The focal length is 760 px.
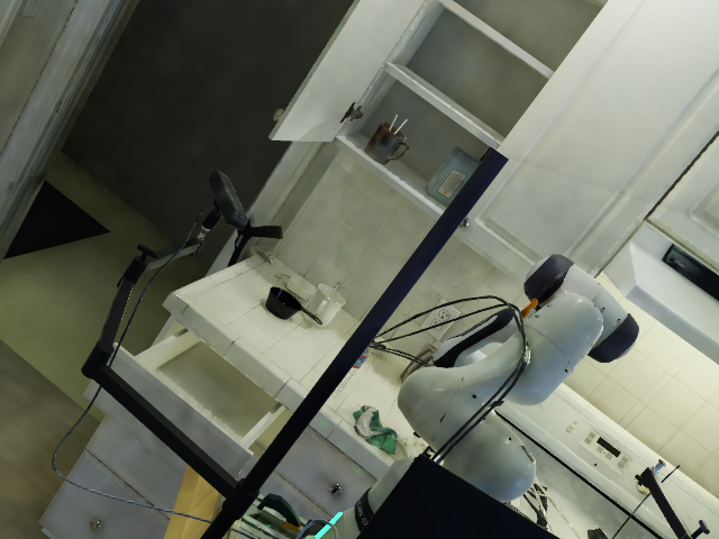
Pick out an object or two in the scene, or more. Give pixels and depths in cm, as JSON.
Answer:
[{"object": "small black pot", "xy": [285, 308], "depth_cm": 201.8}, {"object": "cabinet door", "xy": [363, 33], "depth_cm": 166.0}, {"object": "white mug", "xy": [333, 302], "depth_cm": 209.2}, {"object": "brown mug", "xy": [383, 153], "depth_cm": 201.1}]

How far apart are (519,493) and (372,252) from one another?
1223 mm

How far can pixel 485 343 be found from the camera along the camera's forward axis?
1592 mm

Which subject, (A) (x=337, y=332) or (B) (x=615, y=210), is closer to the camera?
(B) (x=615, y=210)

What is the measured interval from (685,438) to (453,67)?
1.237 m

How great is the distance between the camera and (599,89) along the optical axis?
70.35 inches

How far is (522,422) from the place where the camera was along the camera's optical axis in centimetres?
215.1

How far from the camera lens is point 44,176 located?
2.717m

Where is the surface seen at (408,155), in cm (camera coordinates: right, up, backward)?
(14.3, 33.4, -223.4)

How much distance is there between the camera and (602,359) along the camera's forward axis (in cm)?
134.1

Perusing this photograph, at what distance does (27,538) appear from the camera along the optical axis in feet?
6.961

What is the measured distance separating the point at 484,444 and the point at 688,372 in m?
1.216

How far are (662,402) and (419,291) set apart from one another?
0.752 meters

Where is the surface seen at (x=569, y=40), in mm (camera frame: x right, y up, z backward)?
(563, 615, -2068)

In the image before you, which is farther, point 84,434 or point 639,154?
point 84,434

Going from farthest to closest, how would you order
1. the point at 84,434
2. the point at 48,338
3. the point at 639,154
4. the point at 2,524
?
the point at 48,338
the point at 84,434
the point at 2,524
the point at 639,154

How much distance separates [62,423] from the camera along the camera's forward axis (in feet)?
8.447

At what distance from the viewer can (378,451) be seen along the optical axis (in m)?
1.767
